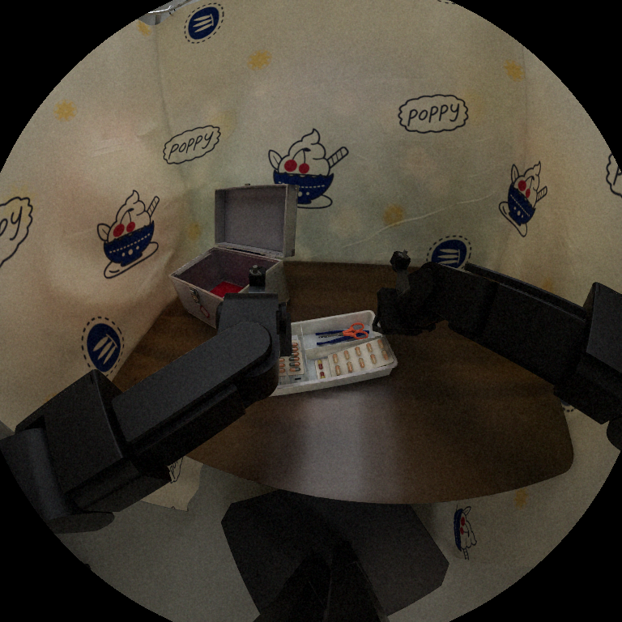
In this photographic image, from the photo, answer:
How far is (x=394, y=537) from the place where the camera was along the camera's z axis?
0.452 metres

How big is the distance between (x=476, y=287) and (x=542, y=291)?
7.2 cm

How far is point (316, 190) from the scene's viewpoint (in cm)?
54.2

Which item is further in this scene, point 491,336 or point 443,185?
point 443,185

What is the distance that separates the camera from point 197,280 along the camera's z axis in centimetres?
58.7

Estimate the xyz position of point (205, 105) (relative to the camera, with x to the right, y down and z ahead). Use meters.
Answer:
(-0.309, -0.600, 0.447)

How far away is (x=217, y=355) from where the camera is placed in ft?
0.566

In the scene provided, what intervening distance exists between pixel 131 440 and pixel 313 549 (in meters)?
0.742

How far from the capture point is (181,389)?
5.84 inches

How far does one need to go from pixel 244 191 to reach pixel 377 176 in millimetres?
334

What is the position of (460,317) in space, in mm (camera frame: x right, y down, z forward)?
(158, 7, 213)

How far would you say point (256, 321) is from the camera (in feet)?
0.709

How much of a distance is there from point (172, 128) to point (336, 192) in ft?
1.775

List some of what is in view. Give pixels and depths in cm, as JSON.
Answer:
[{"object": "silver medicine box", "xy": [252, 206], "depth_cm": 53.0}, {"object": "white plastic tray", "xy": [313, 354], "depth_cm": 42.2}]

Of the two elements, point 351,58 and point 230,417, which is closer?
point 230,417

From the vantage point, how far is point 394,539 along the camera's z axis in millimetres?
446

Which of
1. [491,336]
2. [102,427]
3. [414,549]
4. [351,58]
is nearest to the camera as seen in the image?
[102,427]

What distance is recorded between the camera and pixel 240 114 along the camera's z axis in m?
0.458
